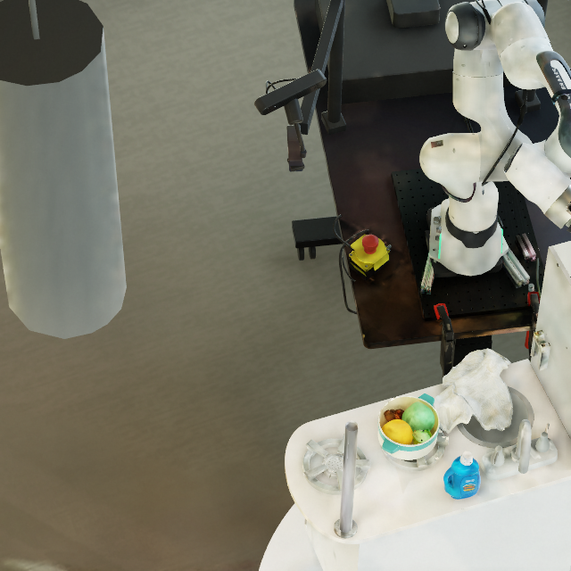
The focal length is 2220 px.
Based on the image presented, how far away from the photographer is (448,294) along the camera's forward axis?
515.3 centimetres

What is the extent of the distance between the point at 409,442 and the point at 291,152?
29.79 inches

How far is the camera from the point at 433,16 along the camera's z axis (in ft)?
18.28

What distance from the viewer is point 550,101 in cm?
555.2

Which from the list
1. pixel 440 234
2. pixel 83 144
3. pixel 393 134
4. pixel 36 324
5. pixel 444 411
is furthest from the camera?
pixel 393 134

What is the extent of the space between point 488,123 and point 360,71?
707 millimetres

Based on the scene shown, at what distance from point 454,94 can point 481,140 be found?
0.12 m

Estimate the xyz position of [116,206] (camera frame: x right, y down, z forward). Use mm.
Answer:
(-226, -106, 2963)

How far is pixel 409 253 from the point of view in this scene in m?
5.24

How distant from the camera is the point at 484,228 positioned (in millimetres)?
5058

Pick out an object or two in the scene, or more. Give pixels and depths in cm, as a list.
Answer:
- white pot (401,451): 441.7 cm
- blue bottle (457,487): 438.3 cm
- stop button (374,247): 515.2 cm
- yellow toy food (393,432): 441.4 cm
- crumpled towel (491,393): 456.6 cm

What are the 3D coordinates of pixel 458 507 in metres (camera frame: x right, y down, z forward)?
(0.343, 0.441, 4.410)

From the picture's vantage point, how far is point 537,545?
4.63m

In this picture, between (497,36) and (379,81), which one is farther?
(379,81)

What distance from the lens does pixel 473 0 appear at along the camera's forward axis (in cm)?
565.1

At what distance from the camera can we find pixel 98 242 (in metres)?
2.95

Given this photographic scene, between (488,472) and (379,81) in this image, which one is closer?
(488,472)

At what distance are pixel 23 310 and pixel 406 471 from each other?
157.1cm
